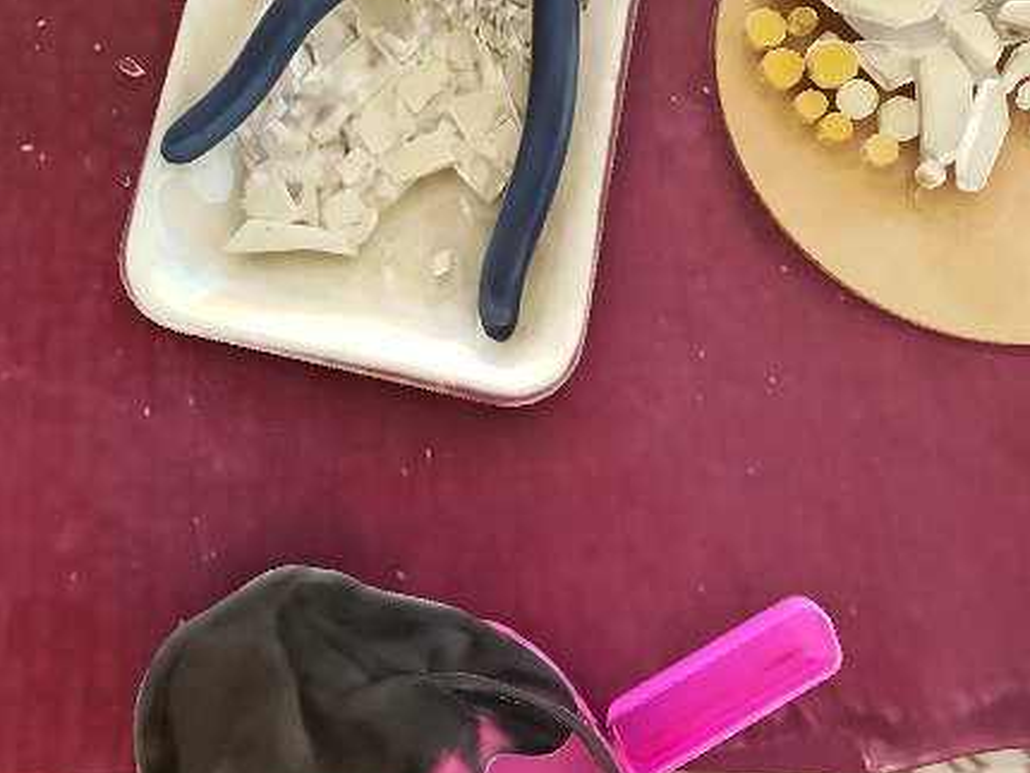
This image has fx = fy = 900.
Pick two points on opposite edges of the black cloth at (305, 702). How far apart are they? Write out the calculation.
Actual span ≈ 12.8 cm
Edges: (136, 702), (576, 702)
Span in pixels = 576 - 136 = 440 px
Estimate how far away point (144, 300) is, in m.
0.295
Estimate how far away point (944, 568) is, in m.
0.305
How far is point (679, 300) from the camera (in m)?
0.322
